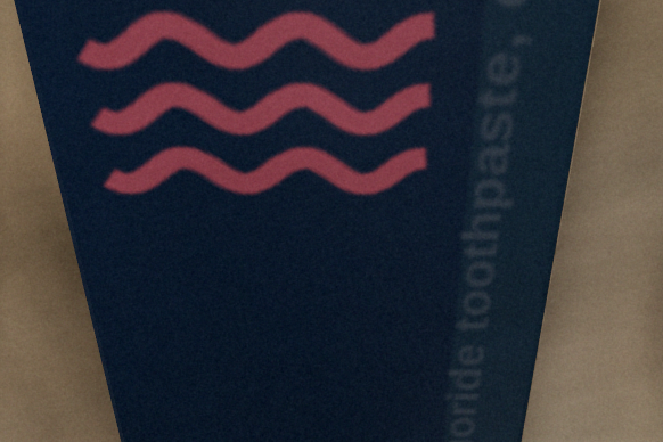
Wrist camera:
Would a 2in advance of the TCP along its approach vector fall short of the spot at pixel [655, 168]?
No
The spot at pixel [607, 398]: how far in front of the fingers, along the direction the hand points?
0.018m.
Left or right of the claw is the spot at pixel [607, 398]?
I'd say right.
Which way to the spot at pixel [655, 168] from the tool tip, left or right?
Right!
